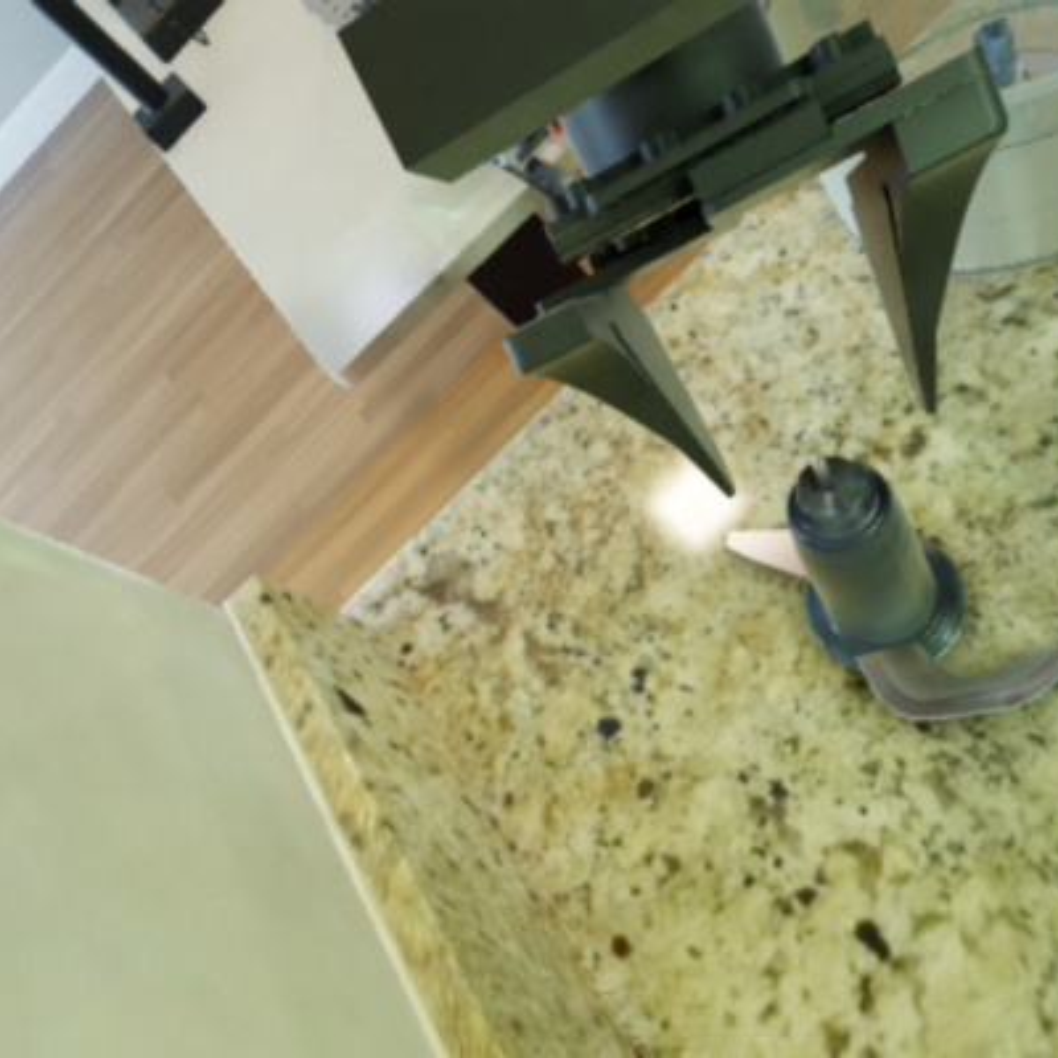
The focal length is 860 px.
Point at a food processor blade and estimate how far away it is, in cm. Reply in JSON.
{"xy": [860, 562], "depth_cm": 29.3}
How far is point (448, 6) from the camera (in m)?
0.142
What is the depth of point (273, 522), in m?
1.963
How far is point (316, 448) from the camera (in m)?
1.989
